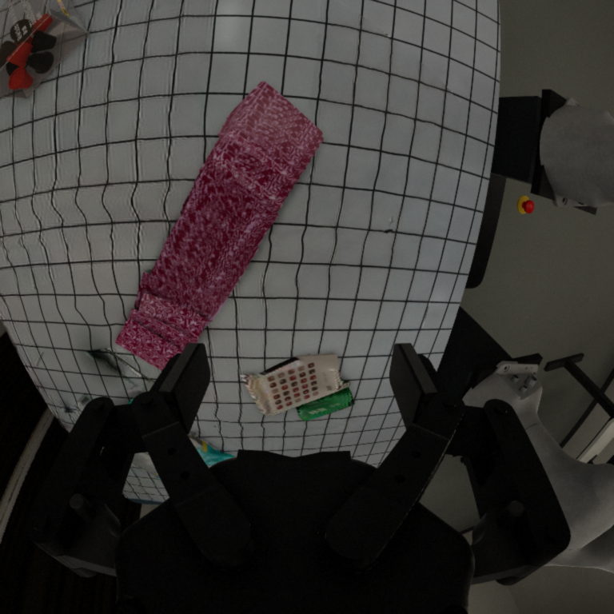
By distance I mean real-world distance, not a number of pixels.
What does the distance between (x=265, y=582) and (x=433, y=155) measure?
0.393m

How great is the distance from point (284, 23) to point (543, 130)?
37.1cm

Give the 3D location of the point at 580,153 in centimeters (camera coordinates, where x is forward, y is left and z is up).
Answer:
(24.3, -35.8, 20.0)

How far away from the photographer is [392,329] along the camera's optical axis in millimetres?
431

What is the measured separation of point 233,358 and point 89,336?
220mm

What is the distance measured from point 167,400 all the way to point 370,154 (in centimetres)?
31.4

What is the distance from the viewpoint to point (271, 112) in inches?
10.44

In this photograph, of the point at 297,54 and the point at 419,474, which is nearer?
the point at 419,474

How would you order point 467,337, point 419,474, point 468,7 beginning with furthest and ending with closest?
1. point 467,337
2. point 468,7
3. point 419,474

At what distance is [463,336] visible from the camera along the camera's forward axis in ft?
2.057

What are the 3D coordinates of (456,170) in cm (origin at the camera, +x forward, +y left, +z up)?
(32.3, -18.9, 17.2)

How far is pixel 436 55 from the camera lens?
246mm

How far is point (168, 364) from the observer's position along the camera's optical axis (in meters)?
0.117

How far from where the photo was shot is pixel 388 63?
0.821 feet

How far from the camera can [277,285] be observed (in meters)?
0.368

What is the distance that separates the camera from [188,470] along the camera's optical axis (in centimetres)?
6.1

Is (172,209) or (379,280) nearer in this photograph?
(172,209)
